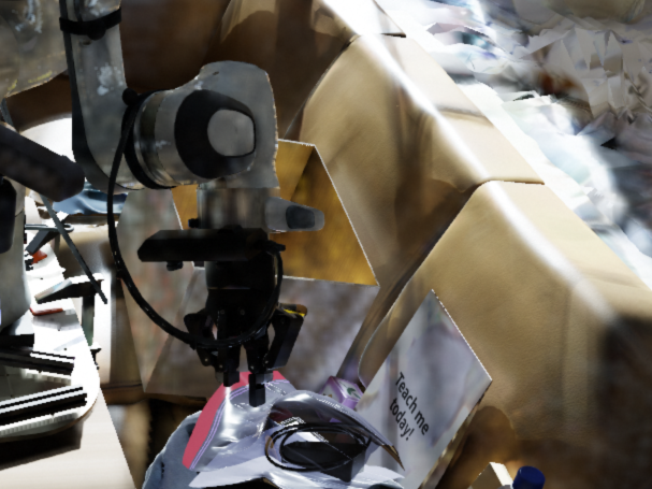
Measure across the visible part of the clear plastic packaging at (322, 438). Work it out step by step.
True span ≈ 19.9 cm
Edge pixels: (195, 424), (394, 446)
Apparent span = sqrt((394 - 195)^2 + (446 - 424)^2) = 200 px
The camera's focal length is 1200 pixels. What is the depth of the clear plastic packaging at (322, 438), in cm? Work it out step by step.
Distance from the camera = focal length * true span / apparent span = 1200 * 19.9 / 200 = 119.4 cm
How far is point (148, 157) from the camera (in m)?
1.167
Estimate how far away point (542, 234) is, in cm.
172.8
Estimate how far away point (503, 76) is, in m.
2.566
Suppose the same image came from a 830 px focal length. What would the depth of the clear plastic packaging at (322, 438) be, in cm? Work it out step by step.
Distance from the camera = focal length * true span / apparent span = 830 * 19.9 / 200 = 82.6 cm
